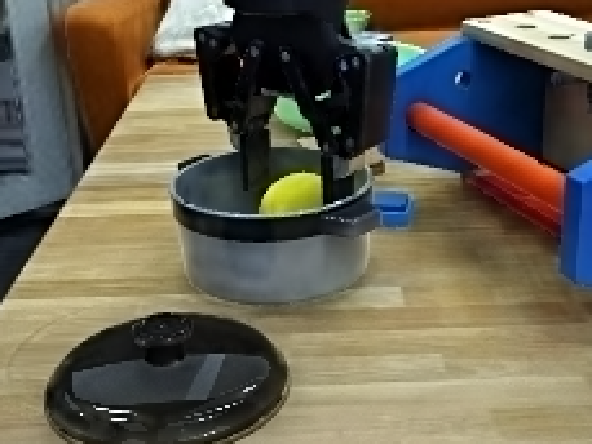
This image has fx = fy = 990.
Please tell me the depth of the spot at <133, 205> as seen from the camera. Give it in inches.
29.2 inches.

Depth check: is the black pot lid at <171, 360> in front of the spot at <404, 91> from the camera's point of view? True or false?
True.

Is the spot at <337, 91> nearer the camera than the spot at <177, 354> is? True or false?
False.

Which object lies further away from the lens, the spot at <381, 81> or the spot at <182, 120>?
The spot at <182, 120>.

